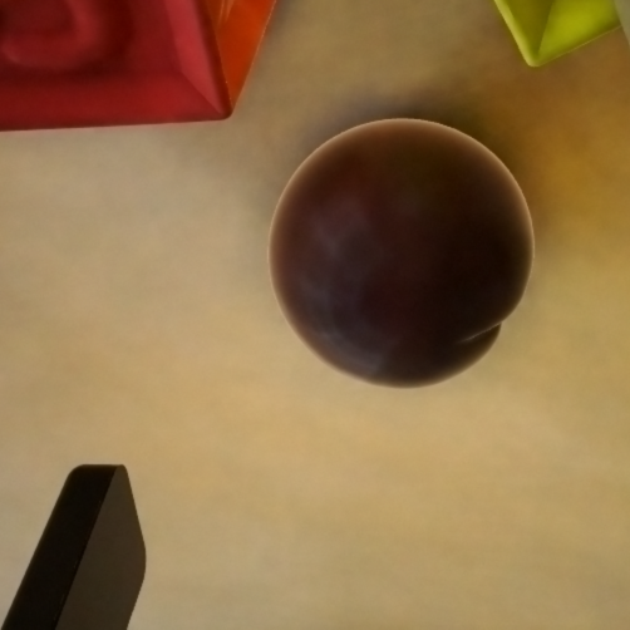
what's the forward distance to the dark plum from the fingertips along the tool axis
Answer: 3.7 cm
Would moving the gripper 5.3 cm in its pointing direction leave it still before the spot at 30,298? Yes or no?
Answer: yes
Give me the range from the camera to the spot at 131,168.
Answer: 21.9 cm
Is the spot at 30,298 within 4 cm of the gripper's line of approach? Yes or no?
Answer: no
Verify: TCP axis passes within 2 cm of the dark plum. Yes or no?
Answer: yes
